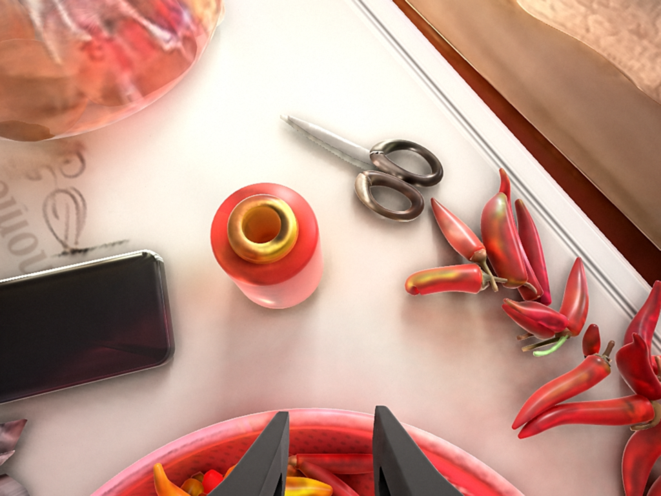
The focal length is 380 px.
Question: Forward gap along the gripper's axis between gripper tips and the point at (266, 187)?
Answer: about 0.117 metres

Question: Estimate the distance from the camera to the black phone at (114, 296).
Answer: about 0.265 metres

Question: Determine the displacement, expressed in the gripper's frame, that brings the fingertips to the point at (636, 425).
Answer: 0.191 metres to the right; 0.105 metres down; 0.109 metres forward

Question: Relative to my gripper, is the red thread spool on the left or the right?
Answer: left

